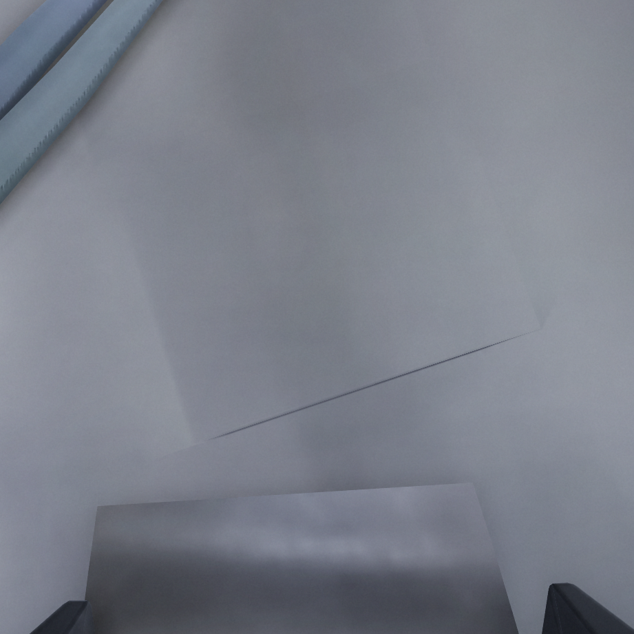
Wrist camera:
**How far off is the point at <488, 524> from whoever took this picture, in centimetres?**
The depth is 16.6 cm.

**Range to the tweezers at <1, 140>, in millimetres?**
The camera is 165 mm from the tweezers at <1, 140>.

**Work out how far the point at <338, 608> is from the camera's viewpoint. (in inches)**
About 4.5 in.

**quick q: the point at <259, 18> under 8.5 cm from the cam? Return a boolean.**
False

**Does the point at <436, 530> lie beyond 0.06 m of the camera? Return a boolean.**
True

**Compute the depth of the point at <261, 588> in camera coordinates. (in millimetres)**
Depth: 116 mm.

